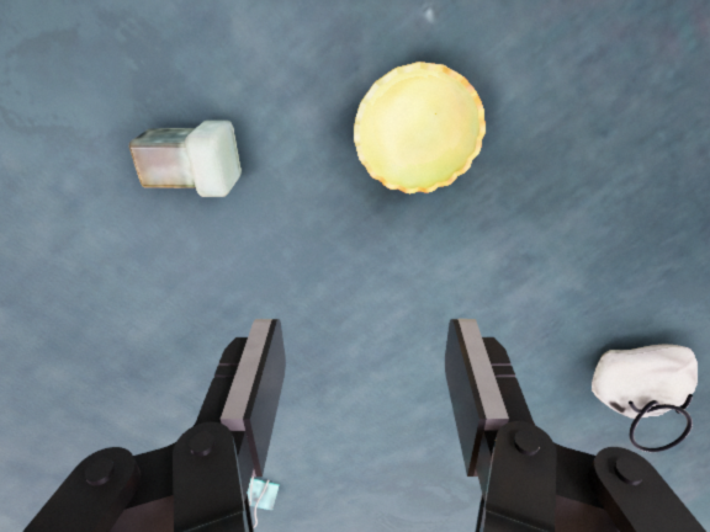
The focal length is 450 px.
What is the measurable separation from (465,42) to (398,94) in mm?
29

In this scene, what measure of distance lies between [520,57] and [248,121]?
103mm

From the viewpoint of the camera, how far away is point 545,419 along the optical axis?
0.27 m

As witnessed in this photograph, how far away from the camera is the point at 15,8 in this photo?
15.8 centimetres

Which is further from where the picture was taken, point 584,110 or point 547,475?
point 584,110

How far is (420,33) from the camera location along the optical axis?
157mm

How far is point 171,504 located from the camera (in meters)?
0.09

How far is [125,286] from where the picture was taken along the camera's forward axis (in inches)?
8.87

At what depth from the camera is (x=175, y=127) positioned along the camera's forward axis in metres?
0.18

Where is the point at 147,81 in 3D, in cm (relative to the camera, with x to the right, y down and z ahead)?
(-7.7, -6.8, 17.0)

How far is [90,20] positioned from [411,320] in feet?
0.59

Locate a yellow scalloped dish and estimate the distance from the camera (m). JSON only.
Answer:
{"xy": [444, 112], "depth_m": 0.167}

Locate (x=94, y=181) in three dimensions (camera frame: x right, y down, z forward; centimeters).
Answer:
(-11.0, -3.6, 19.4)

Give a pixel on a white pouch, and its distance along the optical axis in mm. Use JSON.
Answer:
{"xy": [647, 387], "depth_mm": 225}

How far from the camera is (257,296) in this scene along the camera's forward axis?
226mm

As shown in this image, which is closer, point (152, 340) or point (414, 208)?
point (414, 208)

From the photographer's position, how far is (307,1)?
15.3 centimetres

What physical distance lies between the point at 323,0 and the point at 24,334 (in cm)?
22.9
